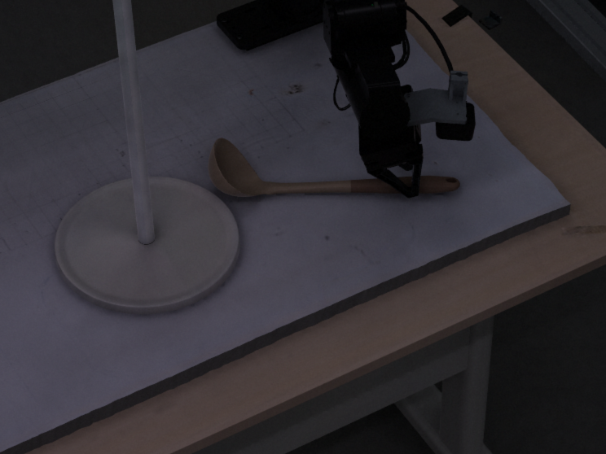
Checking: how far is the ladle @ (226, 179) from my camera right now?
1: 4.59 meters 2: 2.40 meters 3: 8.77 meters
Answer: 2: 2.40 meters
What's the distance from my viewpoint to the spot at (515, 10)?
1: 7.74 meters 2: 3.65 meters 3: 0.81 meters 4: 1.72 meters
Answer: 2: 3.65 meters
1 meter: is the spot at (445, 45) farther than that from the camera?
1: Yes 2: No
Answer: 1: Yes
Could you check if the spot at (366, 179) is closer to the camera than 1 meter?
1: Yes 2: No
Answer: 2: No
What's farther from the viewpoint: the spot at (14, 433) or the spot at (283, 73)?
1: the spot at (283, 73) 2: the spot at (14, 433)
Answer: 1: the spot at (283, 73)
What's the distance from my viewpoint to the spot at (142, 233)?
1: 10.93 meters 2: 23.79 meters 3: 2.31 meters 4: 5.02 meters
Answer: 3: 2.31 meters
